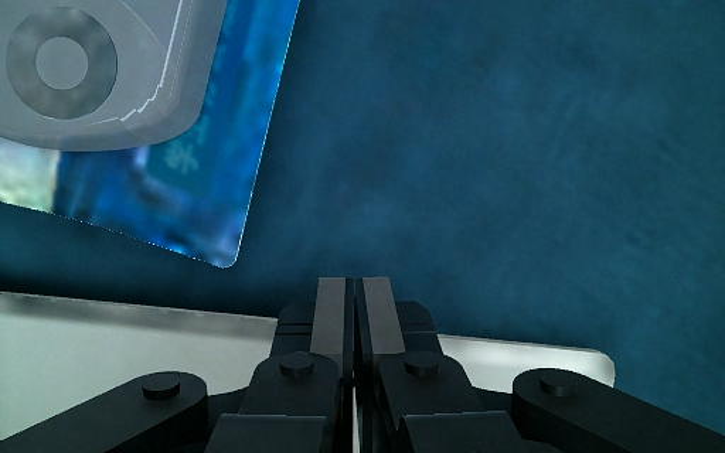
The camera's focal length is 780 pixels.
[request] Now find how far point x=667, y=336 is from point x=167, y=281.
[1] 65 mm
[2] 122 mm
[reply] [2]
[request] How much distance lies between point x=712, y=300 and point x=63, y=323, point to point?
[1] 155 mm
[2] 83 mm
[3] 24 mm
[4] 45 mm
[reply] [1]
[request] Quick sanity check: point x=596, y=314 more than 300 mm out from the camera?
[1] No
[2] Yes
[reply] [1]
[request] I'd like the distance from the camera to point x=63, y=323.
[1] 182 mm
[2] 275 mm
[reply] [1]
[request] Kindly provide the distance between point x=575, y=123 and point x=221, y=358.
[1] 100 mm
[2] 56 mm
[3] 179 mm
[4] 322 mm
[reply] [1]
